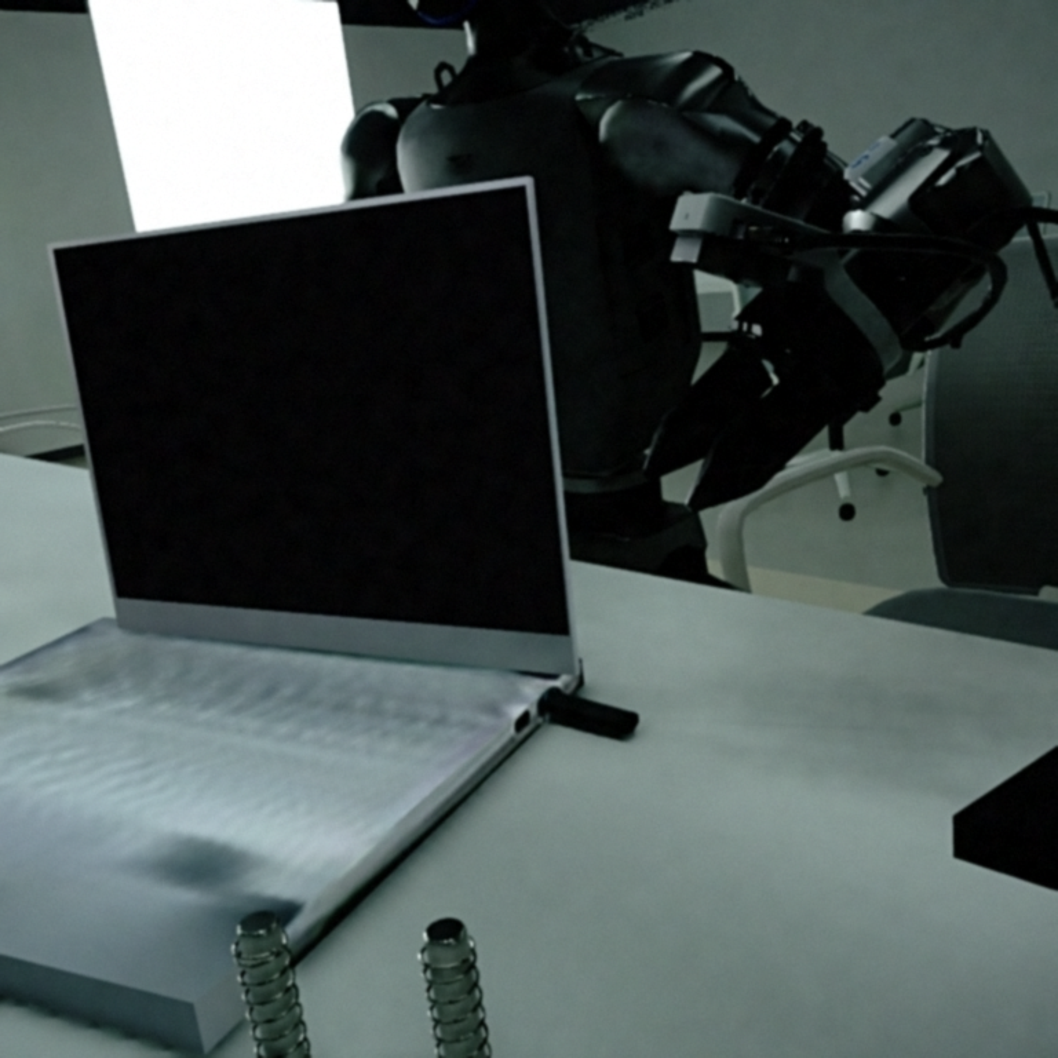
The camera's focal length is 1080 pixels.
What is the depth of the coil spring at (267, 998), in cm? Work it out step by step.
Physical span ≈ 1.6 cm
Opposite edges: (245, 1004), (298, 992)
Span in the image = √((298 − 245)² + (1004 − 992)²) = 54 px
Depth = focal length × physical span ÷ span in the image = 1080 × 1.6 ÷ 54 = 32.0 cm
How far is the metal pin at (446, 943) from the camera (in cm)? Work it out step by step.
Physical span ≈ 1.2 cm
Opposite edges: (442, 919), (450, 964)
Span in the image = √((450 − 442)² + (964 − 919)²) = 46 px
Depth = focal length × physical span ÷ span in the image = 1080 × 1.2 ÷ 46 = 28.2 cm
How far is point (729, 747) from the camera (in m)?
0.499
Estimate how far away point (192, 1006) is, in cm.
33.9
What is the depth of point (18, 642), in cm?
77.8
